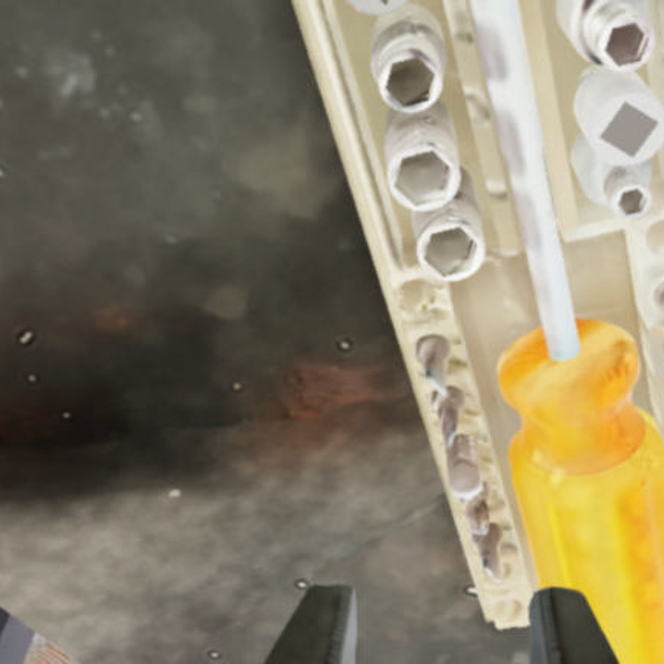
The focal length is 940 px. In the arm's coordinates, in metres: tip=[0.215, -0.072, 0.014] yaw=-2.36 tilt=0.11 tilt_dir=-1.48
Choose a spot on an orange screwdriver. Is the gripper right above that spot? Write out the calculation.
Orange screwdriver: at (600, 481)
Spot straight below the gripper: (416, 255)
Offset right in the picture: about 0.033 m
Offset up in the picture: about -0.028 m
Picture right, in the arm's axes = (cos(yaw), sin(yaw)) = (cos(-2.36), sin(-2.36)) = (-0.710, -0.704)
Picture up, in the arm's axes = (-sin(yaw), cos(yaw)) = (0.704, -0.710)
Move = offset right * picture right + offset up * picture up = 0.033 * (-0.710, -0.704) + (-0.028) * (0.704, -0.710) = (-0.043, -0.003) m
New position = tip + move = (0.215, -0.072) + (-0.043, -0.003) = (0.172, -0.075) m
Distance to move = sqrt((-0.043)^2 + (-0.003)^2) = 0.043 m
Lined up (within 0.02 m)? 0.043 >= 0.02, so no
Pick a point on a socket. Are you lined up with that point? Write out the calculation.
Socket: at (408, 56)
Spot straight below the gripper: (416, 255)
Offset right in the picture: about -0.003 m
Offset up in the picture: about 0.044 m
Picture right, in the arm's axes = (cos(yaw), sin(yaw)) = (cos(-2.36), sin(-2.36)) = (-0.710, -0.704)
Picture up, in the arm's axes = (-sin(yaw), cos(yaw)) = (0.704, -0.710)
Move = offset right * picture right + offset up * picture up = -0.003 * (-0.710, -0.704) + 0.044 * (0.704, -0.710) = (0.033, -0.029) m
New position = tip + move = (0.215, -0.072) + (0.033, -0.029) = (0.248, -0.101) m
Distance to move = sqrt(0.033^2 + (-0.029)^2) = 0.044 m
Lined up (within 0.02 m)? 0.044 >= 0.02, so no
